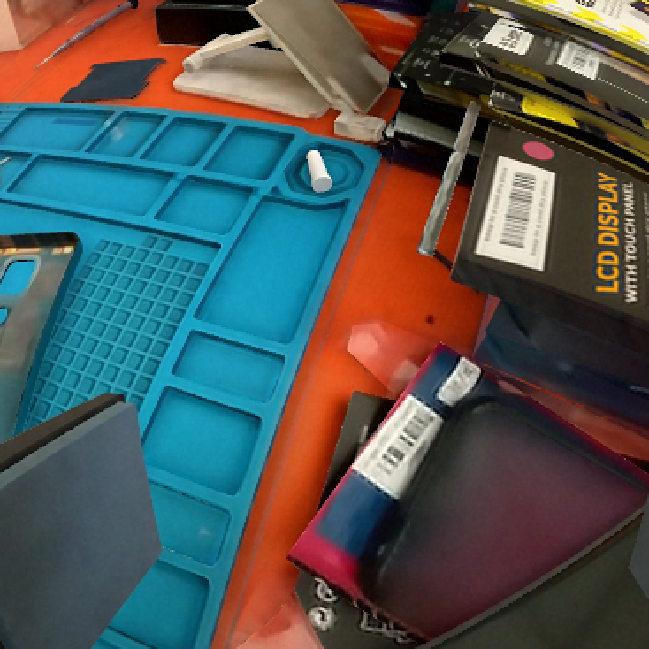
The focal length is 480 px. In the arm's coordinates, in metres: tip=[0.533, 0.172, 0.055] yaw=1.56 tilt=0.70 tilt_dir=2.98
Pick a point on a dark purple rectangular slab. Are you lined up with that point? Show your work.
Dark purple rectangular slab: pixel (453, 547)
Going straight down, the gripper lands at: (361, 545)
Offset right in the image: about 0.030 m
Offset up in the image: about 0.000 m
Image right, in the arm's axes = (cos(yaw), sin(yaw)) = (cos(1.56), sin(1.56)) = (0.011, 1.000)
Image up, in the arm's axes = (-sin(yaw), cos(yaw)) = (-1.000, 0.011)
Move = offset right * image right + offset up * image up = 0.030 * (0.011, 1.000) + 0.000 * (-1.000, 0.011) = (0.000, 0.030) m
New position = tip + move = (0.533, 0.172) + (0.000, 0.030) = (0.533, 0.202) m
Length of the move = sqrt(0.000^2 + 0.030^2) = 0.030 m
Lined up (within 0.02 m)? 0.030 >= 0.02, so no
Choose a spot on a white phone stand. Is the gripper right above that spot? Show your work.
White phone stand: pixel (220, 69)
Going straight down, the gripper lands at: (361, 545)
Offset right in the image: about -0.115 m
Offset up in the image: about 0.272 m
Image right, in the arm's axes = (cos(yaw), sin(yaw)) = (cos(1.56), sin(1.56)) = (0.011, 1.000)
Image up, in the arm's axes = (-sin(yaw), cos(yaw)) = (-1.000, 0.011)
Move = offset right * image right + offset up * image up = -0.115 * (0.011, 1.000) + 0.272 * (-1.000, 0.011) = (-0.273, -0.112) m
New position = tip + move = (0.533, 0.172) + (-0.273, -0.112) = (0.260, 0.060) m
Length of the move = sqrt((-0.273)^2 + (-0.112)^2) = 0.295 m
Lined up (within 0.02 m)? 0.295 >= 0.02, so no
